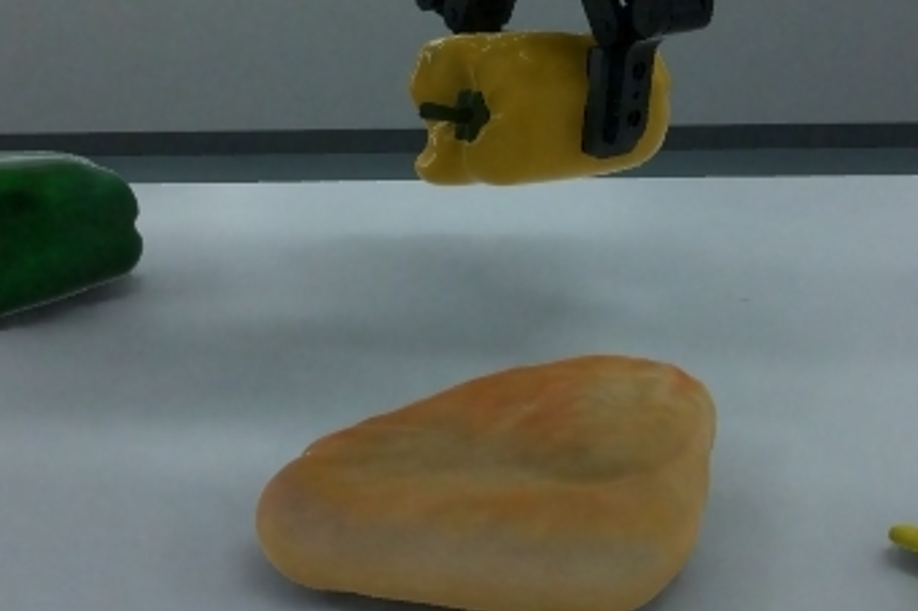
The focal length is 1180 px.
Measured along its longest side, the golden-brown bread is about 4 in.
Of the yellow pepper at (528, 79) and the green pepper at (65, 205), the more distant from the viewpoint is the green pepper.
Seen from the camera, the golden-brown bread lies at a depth of 12 in.
